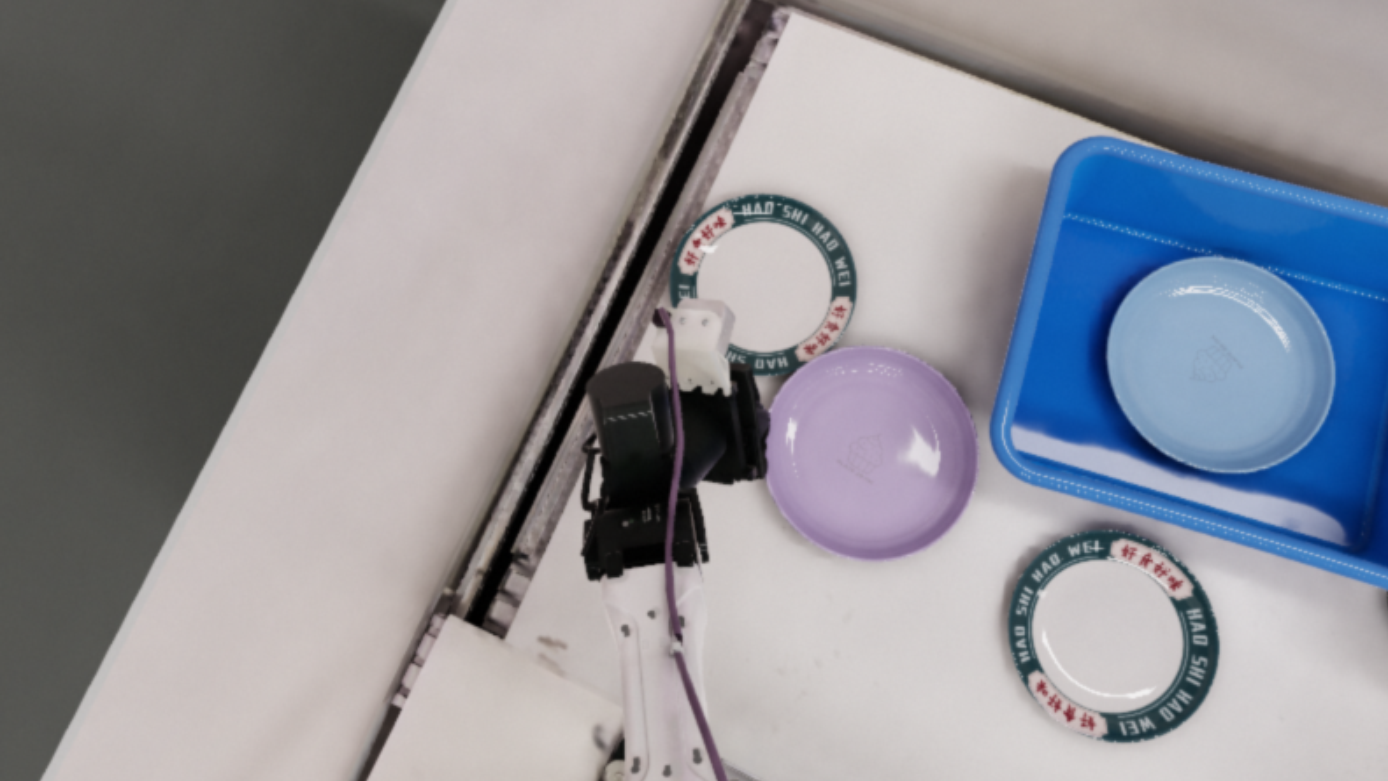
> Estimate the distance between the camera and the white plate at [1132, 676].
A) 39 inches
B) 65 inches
A
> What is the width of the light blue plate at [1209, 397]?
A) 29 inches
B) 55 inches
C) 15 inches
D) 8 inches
D
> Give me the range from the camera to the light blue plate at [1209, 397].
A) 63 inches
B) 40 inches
B
